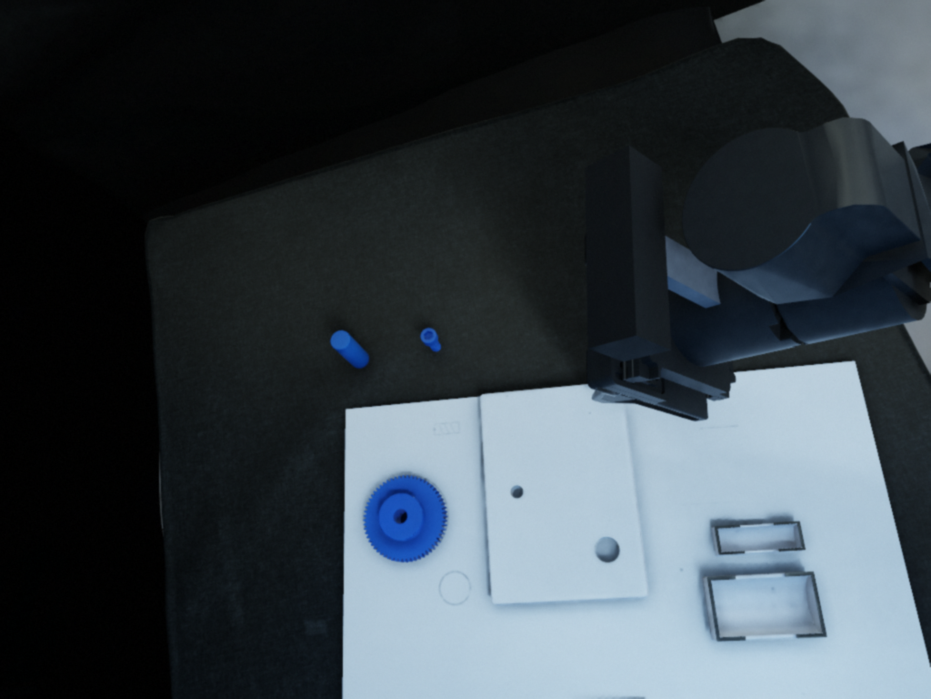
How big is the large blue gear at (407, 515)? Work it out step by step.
Real span ≈ 6.1 cm
Opposite edges: (380, 552), (431, 484)
Span in the image = √((431 − 380)² + (552 − 484)²) = 85 px
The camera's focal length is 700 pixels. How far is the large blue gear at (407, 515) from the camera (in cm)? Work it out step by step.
Depth = focal length × real span ÷ span in the image = 700 × 6.1 ÷ 85 = 50.2 cm
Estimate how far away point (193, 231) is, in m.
0.651
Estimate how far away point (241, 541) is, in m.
0.548
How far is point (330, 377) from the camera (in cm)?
58.2
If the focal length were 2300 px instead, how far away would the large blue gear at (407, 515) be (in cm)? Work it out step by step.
Depth = focal length × real span ÷ span in the image = 2300 × 6.1 ÷ 85 = 165.1 cm
